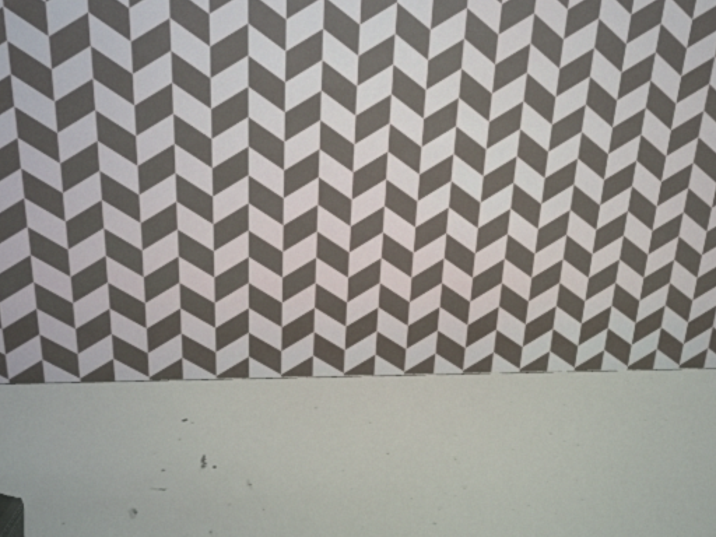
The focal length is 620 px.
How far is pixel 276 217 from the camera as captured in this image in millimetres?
456

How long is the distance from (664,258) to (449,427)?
10.17 inches

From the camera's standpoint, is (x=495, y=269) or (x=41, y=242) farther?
(x=495, y=269)

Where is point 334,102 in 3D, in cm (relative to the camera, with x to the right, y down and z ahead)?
(-1.6, -11.7, 44.1)

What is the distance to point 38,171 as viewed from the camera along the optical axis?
0.424 m

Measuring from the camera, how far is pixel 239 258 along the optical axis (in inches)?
18.12

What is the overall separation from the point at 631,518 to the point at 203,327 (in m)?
0.314

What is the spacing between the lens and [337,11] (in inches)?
16.76

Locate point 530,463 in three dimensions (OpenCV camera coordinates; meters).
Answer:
(0.102, 0.115, 0.359)

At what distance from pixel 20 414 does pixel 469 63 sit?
0.381m

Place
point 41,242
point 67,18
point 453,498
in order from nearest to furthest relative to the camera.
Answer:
point 453,498 → point 67,18 → point 41,242

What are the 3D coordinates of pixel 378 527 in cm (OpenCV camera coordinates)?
(1.0, 12.7, 29.9)

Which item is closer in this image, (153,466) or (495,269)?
(153,466)

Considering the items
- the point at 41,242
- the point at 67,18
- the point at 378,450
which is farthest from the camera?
the point at 41,242

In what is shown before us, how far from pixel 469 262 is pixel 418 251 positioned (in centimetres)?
4.3

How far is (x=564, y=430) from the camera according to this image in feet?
1.305

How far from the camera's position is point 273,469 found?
1.121 feet

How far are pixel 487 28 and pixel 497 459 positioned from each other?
29.6 cm

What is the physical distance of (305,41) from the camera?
16.83 inches

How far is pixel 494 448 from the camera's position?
1.224ft

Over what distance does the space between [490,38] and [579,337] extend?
0.255 metres

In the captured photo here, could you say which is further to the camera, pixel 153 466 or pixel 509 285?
pixel 509 285

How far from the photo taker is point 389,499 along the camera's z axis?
321 millimetres
